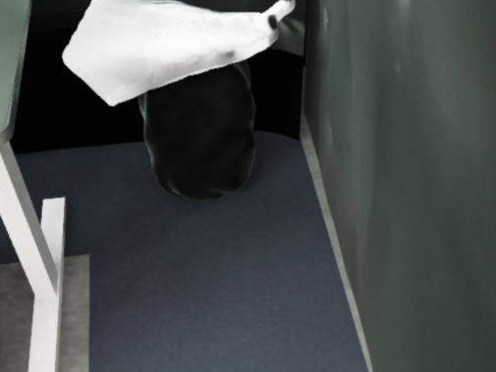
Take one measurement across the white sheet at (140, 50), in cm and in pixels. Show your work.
Actual span ≈ 44.7 cm
Opposite edges: (64, 50), (262, 50)
Apparent span = 262 − 64 = 198 px
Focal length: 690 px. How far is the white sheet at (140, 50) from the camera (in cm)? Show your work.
Depth = focal length × actual span / apparent span = 690 × 44.7 / 198 = 155.8 cm
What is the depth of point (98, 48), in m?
1.50
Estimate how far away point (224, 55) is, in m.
1.53
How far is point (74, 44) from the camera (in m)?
1.52
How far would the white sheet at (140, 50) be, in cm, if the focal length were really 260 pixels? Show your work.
Depth = focal length × actual span / apparent span = 260 × 44.7 / 198 = 58.7 cm
